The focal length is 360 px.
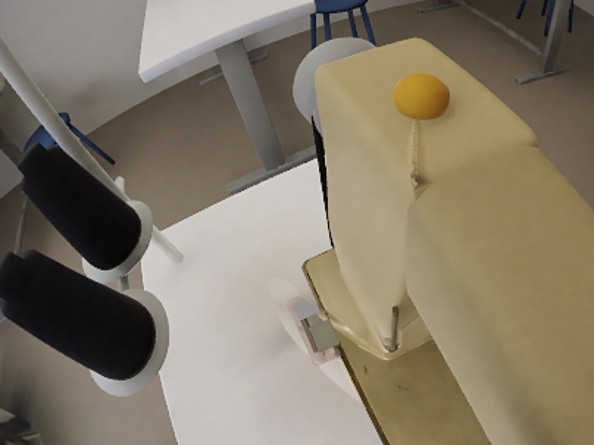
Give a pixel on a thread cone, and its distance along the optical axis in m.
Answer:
(65,306), 0.173 m

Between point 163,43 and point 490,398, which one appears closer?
point 490,398

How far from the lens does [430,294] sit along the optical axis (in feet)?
0.491

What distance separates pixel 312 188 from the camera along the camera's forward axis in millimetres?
462

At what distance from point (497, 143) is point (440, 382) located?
251 mm

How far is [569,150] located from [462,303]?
159.8cm

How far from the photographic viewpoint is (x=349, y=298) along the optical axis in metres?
0.368

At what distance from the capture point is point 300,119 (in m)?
1.656

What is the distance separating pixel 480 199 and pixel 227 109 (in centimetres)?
187.9

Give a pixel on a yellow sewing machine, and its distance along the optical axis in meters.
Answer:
(455, 190), 0.129 meters

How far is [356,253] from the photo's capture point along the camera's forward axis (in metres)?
0.256

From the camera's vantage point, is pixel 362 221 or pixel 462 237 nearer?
pixel 462 237

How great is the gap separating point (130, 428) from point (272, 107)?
1.535m

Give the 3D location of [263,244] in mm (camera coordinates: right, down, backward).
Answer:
(-40, 26, -432)

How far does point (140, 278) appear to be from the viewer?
137.8 cm

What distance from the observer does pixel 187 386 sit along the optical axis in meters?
0.357

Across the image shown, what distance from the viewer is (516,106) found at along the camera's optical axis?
1423mm

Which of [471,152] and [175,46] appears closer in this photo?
[471,152]

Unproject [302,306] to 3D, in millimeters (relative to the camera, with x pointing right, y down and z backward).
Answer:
(5, 88, -377)
